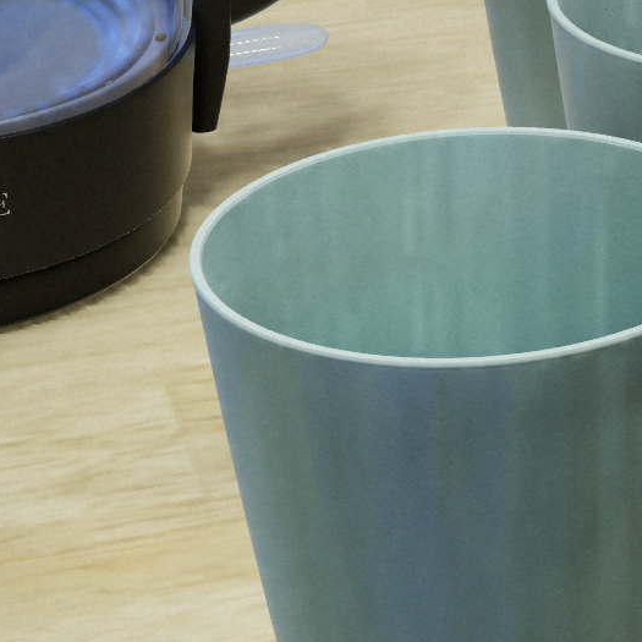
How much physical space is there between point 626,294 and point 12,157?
0.817ft

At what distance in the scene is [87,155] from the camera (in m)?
0.797

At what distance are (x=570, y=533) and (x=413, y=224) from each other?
82 mm

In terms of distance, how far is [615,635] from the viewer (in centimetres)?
52.6

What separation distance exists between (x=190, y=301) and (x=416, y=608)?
30.9cm

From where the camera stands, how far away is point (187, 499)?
0.730 metres

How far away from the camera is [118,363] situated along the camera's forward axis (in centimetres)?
79.2

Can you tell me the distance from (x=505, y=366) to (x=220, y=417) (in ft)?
0.904

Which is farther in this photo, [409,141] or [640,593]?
[409,141]

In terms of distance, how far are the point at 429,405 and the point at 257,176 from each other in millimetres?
393

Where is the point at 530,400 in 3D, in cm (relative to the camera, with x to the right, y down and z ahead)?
(3.1, 1.2, 49.7)

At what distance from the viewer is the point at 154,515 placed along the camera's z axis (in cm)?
72.5

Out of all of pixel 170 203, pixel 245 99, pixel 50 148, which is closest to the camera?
pixel 50 148

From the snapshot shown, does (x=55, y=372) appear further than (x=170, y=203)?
No

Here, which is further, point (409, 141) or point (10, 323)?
point (10, 323)

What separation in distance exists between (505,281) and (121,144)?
0.796ft

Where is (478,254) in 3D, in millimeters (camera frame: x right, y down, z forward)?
(27, -11, 577)

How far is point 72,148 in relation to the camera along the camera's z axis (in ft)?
2.601

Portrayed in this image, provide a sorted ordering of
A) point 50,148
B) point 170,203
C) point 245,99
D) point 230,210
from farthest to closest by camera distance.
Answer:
1. point 245,99
2. point 170,203
3. point 50,148
4. point 230,210

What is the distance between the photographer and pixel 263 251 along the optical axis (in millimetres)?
558

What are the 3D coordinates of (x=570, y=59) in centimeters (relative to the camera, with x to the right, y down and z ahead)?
(4.5, -4.8, 61.6)

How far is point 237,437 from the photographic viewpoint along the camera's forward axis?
1.734 feet

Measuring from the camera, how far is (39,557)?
2.336 feet
